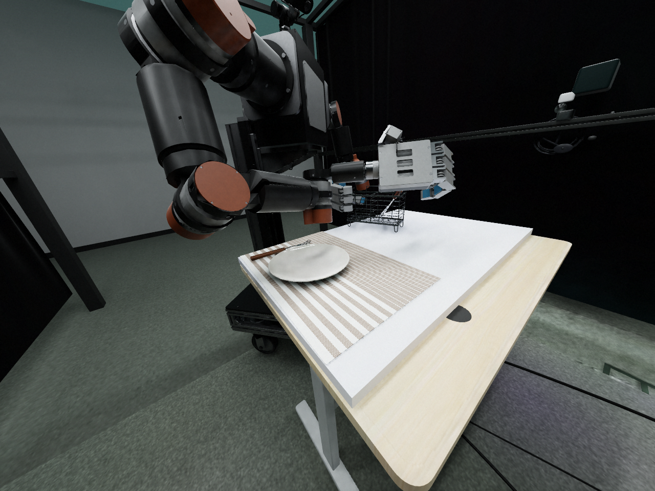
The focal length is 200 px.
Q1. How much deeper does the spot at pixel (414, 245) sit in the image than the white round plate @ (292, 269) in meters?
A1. 0.103m

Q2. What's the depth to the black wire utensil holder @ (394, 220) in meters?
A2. 0.761m

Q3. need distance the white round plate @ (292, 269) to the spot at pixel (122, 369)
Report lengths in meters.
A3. 1.326m

